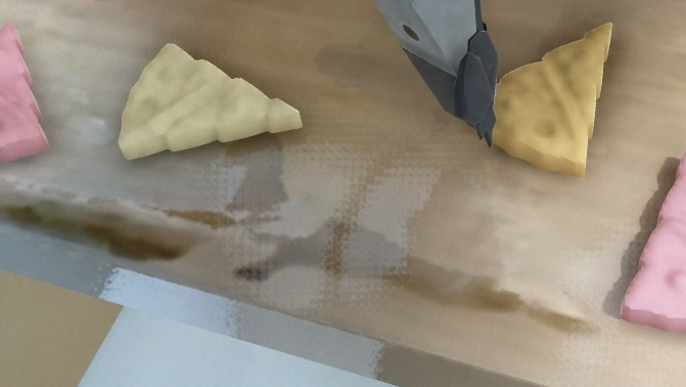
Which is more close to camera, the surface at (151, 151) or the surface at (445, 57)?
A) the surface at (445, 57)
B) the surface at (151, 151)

A

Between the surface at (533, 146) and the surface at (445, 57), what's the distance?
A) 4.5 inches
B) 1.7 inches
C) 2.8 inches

B

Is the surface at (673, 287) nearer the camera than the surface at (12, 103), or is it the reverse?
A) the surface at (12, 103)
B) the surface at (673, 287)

B

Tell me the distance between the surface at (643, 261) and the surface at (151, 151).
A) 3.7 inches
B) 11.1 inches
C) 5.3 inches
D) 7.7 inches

C

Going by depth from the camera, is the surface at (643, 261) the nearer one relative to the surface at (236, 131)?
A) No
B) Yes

B

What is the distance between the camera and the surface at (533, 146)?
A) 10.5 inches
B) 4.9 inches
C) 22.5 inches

A

